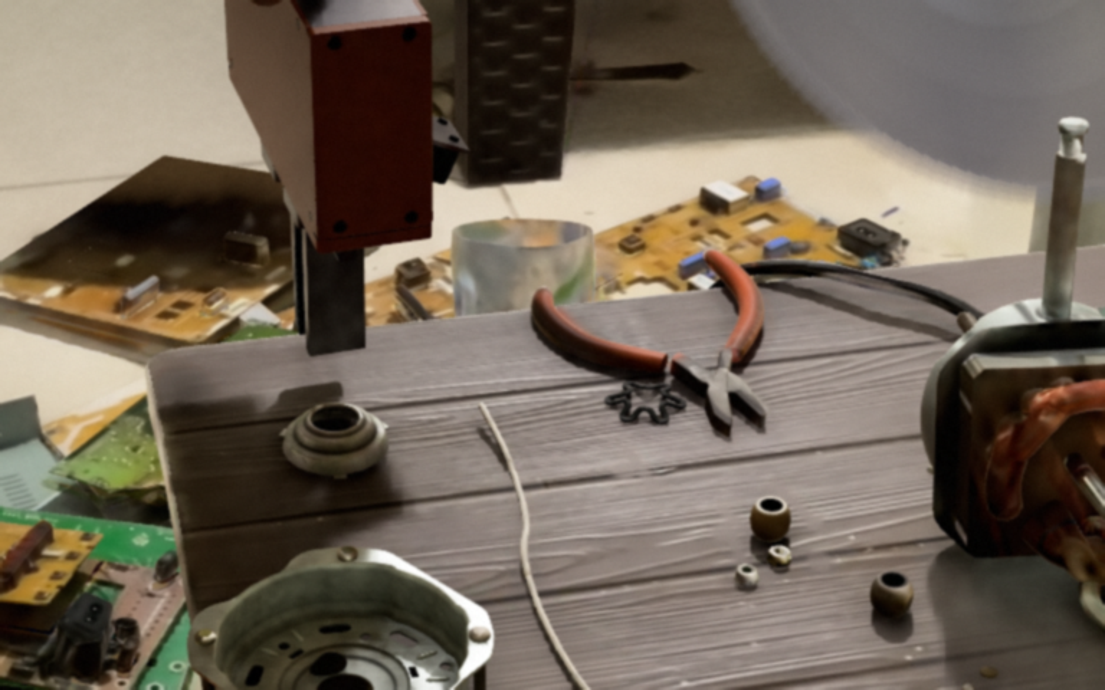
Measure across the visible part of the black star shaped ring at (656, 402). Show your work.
Actual size: about 3.3 cm
Edges: (604, 400), (686, 404)
Size in the image = sqrt((686 - 604)^2 + (404 - 400)^2) = 82 px
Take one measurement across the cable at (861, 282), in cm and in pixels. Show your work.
Actual size: about 10.0 cm
Edges: (752, 261), (969, 304)
Size in the image = sqrt((969 - 752)^2 + (304 - 261)^2) = 221 px
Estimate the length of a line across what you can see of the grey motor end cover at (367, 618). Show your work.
Actual size: about 9.9 cm
Edges: (194, 618), (488, 618)
Size in the image = 488 - 194 = 294 px
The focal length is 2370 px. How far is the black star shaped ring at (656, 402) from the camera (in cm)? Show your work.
Distance from the camera = focal length * actual size / size in the image = 2370 * 3.3 / 82 = 95.4 cm
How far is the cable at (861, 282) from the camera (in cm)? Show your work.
Distance from the camera = focal length * actual size / size in the image = 2370 * 10.0 / 221 = 107.2 cm
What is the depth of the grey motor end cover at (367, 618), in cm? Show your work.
Distance from the camera = focal length * actual size / size in the image = 2370 * 9.9 / 294 = 79.8 cm
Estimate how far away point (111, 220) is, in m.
1.909
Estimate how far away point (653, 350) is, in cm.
100.8
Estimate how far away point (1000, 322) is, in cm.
86.1
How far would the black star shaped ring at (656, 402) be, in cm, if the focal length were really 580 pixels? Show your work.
Distance from the camera = focal length * actual size / size in the image = 580 * 3.3 / 82 = 23.3 cm
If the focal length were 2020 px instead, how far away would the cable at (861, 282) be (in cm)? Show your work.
Distance from the camera = focal length * actual size / size in the image = 2020 * 10.0 / 221 = 91.4 cm
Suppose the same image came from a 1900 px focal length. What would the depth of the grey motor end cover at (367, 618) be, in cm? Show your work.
Distance from the camera = focal length * actual size / size in the image = 1900 * 9.9 / 294 = 64.0 cm
